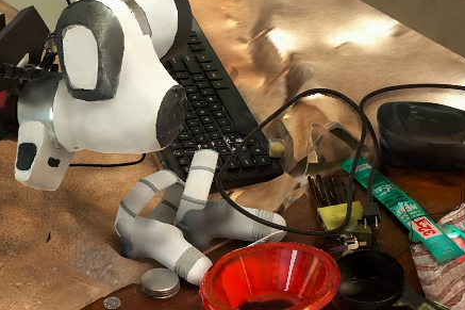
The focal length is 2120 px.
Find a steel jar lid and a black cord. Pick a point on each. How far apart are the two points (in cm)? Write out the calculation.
Steel jar lid: pixel (158, 278), depth: about 236.9 cm
Black cord: pixel (375, 217), depth: about 242.3 cm
Gap in the image plane: about 25.5 cm
Depth gap = 242.3 - 236.9 = 5.4 cm
Straight-line distance = sqrt(gap in the image plane^2 + depth gap^2) = sqrt(25.5^2 + 5.4^2) = 26.1 cm
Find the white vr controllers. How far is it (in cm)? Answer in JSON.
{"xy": [162, 234], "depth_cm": 238.2}
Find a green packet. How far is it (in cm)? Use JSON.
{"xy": [429, 227], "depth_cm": 242.8}
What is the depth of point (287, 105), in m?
2.596
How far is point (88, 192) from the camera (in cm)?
252.9
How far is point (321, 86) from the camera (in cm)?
264.8
